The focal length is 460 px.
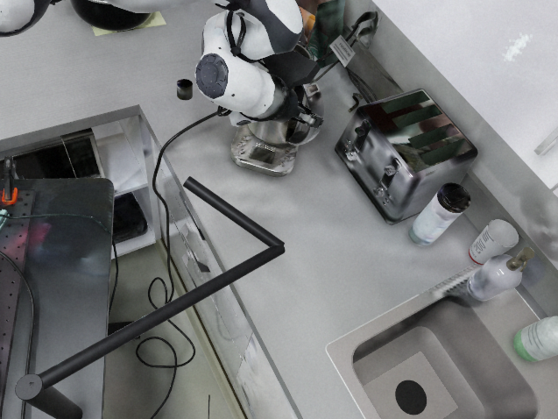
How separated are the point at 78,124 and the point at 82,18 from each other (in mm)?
360

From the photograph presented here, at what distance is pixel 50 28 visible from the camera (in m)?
1.306

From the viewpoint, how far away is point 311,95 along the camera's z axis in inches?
39.81

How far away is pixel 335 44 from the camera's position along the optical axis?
1249mm

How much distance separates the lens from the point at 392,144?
3.406 feet

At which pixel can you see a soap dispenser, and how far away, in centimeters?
(508,278), 96.7 centimeters

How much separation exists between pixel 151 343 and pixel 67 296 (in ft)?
3.130

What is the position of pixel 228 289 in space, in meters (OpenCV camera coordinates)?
(-0.129, 0.204, 1.163)

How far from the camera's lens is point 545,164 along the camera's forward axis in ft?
1.959

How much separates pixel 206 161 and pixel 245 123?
0.905 ft

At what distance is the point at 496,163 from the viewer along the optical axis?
1.078 m

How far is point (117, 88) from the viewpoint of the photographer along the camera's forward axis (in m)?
1.230

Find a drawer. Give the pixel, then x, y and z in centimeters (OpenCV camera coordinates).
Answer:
(221, 332), at (-18.6, 39.7, 147.1)

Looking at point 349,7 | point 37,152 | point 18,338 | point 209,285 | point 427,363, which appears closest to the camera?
point 209,285

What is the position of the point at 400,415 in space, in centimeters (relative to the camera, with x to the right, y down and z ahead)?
(28.8, 48.6, 108.0)

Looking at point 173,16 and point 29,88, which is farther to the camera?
point 173,16

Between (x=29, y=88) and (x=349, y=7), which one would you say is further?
(x=349, y=7)

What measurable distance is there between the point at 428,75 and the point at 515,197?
1.217ft

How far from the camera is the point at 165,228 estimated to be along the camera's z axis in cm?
175.3

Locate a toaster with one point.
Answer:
(397, 177)
